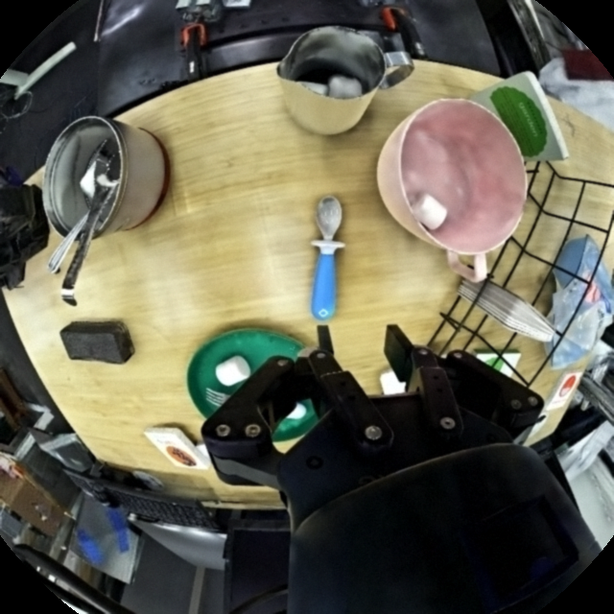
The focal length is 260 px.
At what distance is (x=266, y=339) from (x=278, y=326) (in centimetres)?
2.0

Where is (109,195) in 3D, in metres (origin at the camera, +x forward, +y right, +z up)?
(0.172, -0.173, 0.098)

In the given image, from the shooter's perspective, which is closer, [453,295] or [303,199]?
[303,199]

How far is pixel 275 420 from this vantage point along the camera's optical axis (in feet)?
0.36

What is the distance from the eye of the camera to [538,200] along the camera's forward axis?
234 mm

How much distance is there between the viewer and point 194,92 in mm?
192

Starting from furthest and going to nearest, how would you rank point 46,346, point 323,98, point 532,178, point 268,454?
point 46,346, point 532,178, point 323,98, point 268,454

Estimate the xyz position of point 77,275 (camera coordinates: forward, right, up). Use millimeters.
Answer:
(143, -171, 23)

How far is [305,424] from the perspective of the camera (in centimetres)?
34.3

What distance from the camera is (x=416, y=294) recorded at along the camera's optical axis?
0.28 metres

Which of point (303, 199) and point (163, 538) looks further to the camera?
point (163, 538)

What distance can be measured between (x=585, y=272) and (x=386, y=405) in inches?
14.83

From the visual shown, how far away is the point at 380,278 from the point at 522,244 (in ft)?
0.69

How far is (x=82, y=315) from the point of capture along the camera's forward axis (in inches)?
11.20

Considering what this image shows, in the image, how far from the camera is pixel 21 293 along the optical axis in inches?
10.46

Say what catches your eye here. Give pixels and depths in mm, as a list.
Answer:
- large pink cup [432,161]: 219 mm
- metal jug [312,113]: 172 mm
- small white board book [171,440]: 346 mm
- marshmallow [430,213]: 216 mm
- keyboard [185,506]: 369 mm
- black wire rack [561,336]: 187 mm

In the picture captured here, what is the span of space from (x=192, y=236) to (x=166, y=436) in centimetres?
31.3

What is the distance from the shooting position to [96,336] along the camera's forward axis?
26.3 centimetres
